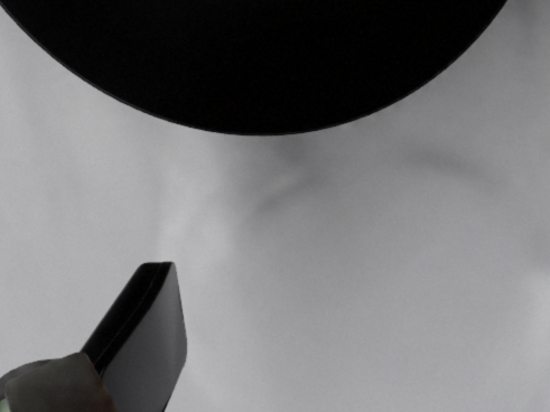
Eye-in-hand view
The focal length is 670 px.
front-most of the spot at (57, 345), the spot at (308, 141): spot at (308, 141)
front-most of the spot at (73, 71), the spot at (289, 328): spot at (73, 71)
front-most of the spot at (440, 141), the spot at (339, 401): spot at (440, 141)
